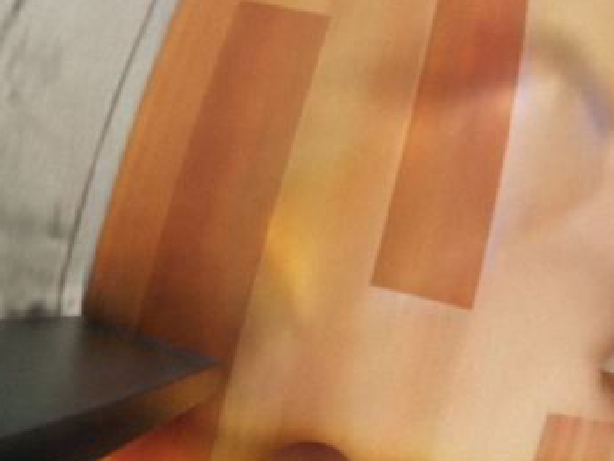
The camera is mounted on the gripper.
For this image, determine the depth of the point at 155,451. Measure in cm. The point at 155,451 is at a depth of 14 cm.
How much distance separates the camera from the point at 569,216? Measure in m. The distance between the lens and the point at 569,216 is 0.14 m.
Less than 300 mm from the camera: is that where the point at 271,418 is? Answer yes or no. Yes.
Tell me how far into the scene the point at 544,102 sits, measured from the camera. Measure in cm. The depth of the point at 544,102 is 14 cm.
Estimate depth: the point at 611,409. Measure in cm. Looking through the camera, the point at 611,409 is about 13 cm away.
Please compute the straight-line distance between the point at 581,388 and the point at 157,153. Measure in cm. The distance of the point at 581,388 from the point at 157,153 is about 14 cm.
